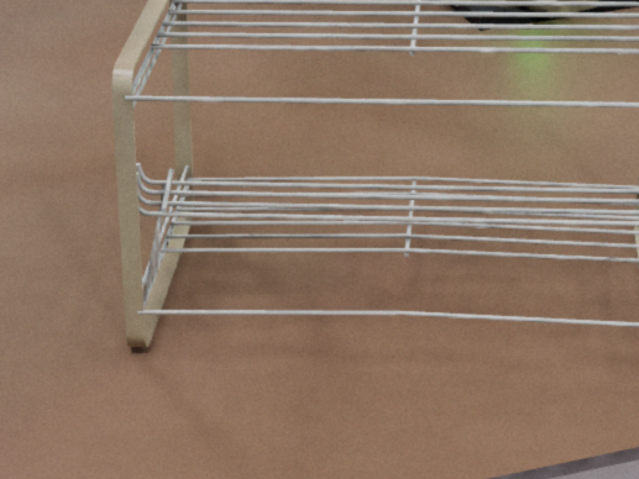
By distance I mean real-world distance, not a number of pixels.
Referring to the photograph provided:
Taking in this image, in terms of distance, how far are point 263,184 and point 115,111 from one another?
113 mm

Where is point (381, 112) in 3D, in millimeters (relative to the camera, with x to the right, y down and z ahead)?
(46, -94, 1248)

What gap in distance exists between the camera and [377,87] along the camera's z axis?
1.293m

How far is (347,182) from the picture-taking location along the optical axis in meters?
1.146

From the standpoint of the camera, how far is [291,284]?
1022mm

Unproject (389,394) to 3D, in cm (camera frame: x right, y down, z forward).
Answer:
(3.8, 8.4, 91.1)

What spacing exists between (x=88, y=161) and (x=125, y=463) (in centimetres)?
37.5

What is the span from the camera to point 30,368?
3.094 ft

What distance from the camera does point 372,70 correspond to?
132.2 centimetres

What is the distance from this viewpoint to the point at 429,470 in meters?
0.848

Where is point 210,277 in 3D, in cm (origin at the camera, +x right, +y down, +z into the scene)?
(-6.7, 2.3, 103.2)

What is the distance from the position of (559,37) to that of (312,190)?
254mm

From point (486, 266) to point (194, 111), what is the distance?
0.317 metres

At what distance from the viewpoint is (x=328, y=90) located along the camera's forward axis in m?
1.288

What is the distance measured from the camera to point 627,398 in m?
0.903

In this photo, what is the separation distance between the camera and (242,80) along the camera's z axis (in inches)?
51.62
